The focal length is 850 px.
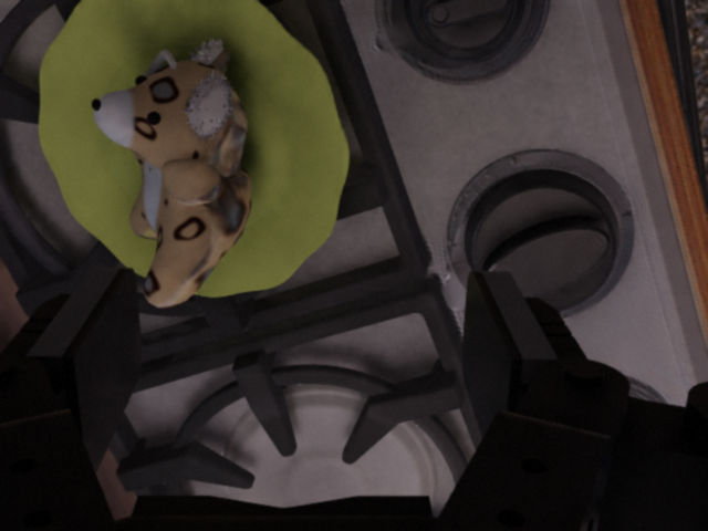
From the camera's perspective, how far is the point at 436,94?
0.260 m

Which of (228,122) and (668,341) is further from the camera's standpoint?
(668,341)

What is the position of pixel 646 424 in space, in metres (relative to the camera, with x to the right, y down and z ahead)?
(0.038, 0.021, 0.111)

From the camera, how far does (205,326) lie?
29.0 centimetres

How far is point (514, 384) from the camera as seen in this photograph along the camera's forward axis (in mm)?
120

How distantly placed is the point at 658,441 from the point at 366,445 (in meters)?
0.191

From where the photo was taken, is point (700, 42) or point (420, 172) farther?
point (700, 42)

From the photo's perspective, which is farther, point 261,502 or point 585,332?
point 261,502

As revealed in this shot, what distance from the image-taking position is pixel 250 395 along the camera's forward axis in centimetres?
28.8

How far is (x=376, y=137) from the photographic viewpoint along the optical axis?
257 mm

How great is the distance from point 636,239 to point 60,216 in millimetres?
192

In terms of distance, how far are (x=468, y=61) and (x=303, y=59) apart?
2.03 inches

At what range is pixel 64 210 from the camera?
289 millimetres

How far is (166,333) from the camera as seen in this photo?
0.975 feet

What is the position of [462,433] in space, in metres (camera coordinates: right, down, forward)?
(0.040, 0.061, 0.308)

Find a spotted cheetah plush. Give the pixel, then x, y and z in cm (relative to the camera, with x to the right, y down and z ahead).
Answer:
(188, 131), at (-4.1, -3.3, 20.8)

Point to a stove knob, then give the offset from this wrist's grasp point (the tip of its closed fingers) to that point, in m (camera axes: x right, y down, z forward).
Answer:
(552, 247), offset (0.068, -0.016, 0.098)

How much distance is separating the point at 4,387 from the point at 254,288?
15.5cm

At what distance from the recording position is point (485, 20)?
0.773 ft
